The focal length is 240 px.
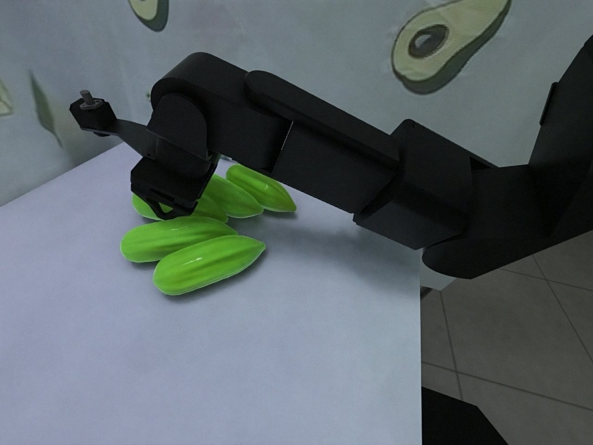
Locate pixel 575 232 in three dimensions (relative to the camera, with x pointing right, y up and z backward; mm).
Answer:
(212, -8, -182)

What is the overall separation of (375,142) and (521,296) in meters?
1.51

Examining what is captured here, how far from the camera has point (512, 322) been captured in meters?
1.10

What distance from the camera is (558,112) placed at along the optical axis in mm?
173

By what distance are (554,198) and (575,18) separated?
0.19 m

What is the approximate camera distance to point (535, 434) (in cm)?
81.9

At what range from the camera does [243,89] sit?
0.641 feet

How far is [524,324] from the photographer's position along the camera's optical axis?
1096mm

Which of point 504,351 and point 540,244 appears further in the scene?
point 504,351

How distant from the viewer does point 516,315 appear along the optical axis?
1122mm

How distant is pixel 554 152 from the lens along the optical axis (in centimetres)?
18.1

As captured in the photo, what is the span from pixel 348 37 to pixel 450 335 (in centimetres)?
118.8

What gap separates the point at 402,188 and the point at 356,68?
0.20 m

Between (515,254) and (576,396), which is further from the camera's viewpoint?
(576,396)

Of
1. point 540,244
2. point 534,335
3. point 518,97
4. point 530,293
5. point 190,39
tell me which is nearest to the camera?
point 540,244

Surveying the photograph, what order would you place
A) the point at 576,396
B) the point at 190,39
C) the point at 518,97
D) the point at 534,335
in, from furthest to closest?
the point at 534,335 → the point at 576,396 → the point at 190,39 → the point at 518,97

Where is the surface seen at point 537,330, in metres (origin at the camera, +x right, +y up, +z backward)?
(1.094, -0.489, -1.082)

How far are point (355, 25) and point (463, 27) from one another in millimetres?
113

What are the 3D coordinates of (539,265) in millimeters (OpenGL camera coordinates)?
(1377, -243, -1352)

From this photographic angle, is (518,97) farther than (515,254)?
Yes

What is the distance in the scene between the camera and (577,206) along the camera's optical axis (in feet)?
0.53

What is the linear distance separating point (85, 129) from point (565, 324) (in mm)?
1803

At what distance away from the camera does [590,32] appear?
228 millimetres
